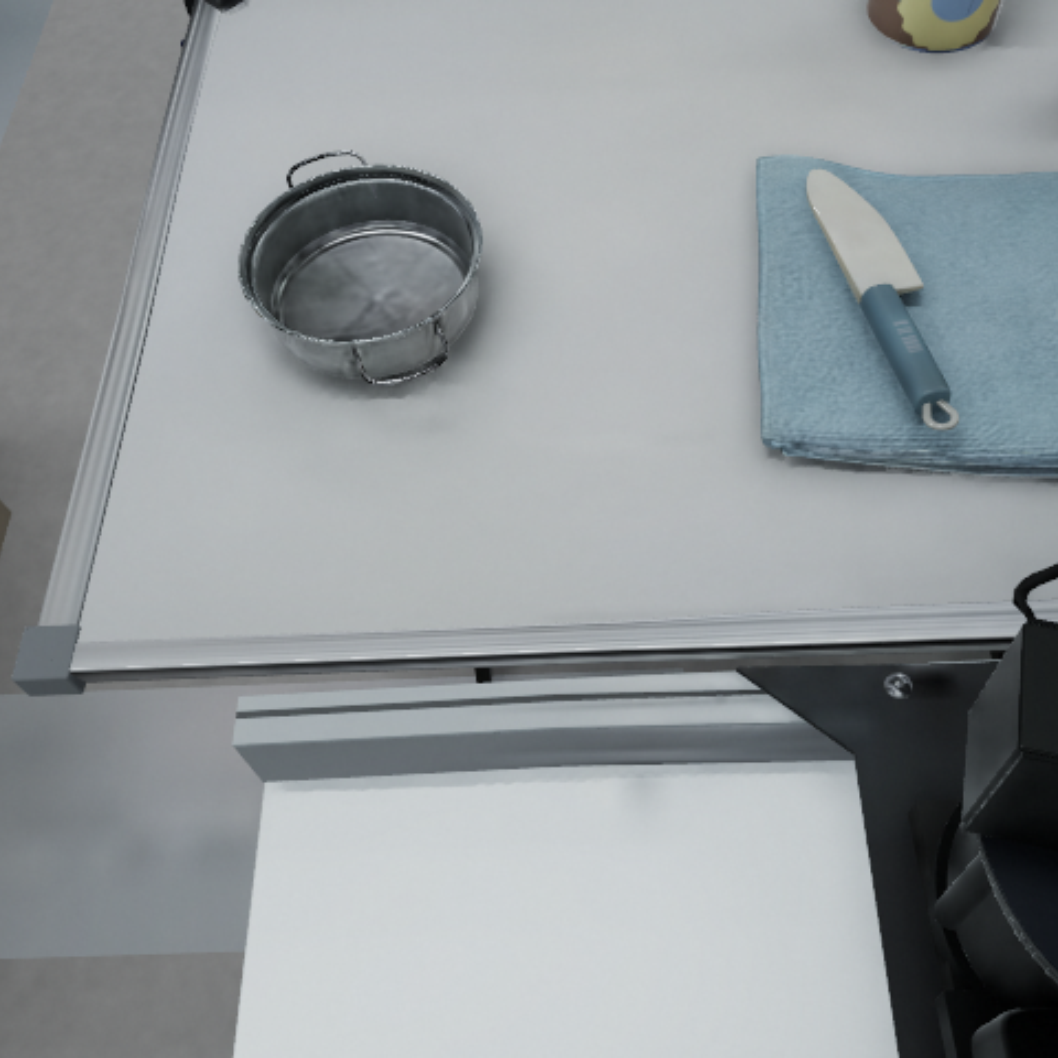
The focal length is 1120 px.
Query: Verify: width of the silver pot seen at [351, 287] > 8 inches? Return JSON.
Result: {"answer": false}
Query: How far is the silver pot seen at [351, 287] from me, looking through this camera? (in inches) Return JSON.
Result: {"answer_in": 18.6}
